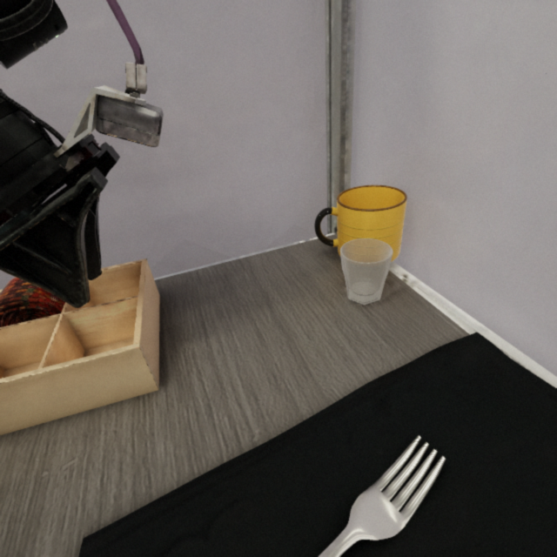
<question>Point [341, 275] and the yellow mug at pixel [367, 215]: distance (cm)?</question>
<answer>8.5 cm</answer>
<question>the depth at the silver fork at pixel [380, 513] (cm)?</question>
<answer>20.9 cm</answer>
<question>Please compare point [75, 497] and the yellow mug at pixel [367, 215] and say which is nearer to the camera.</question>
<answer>Point [75, 497]</answer>
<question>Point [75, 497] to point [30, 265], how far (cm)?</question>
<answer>17.5 cm</answer>
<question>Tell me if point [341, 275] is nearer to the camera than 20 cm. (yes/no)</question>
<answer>No</answer>
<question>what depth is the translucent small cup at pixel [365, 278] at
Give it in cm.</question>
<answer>36.0 cm</answer>
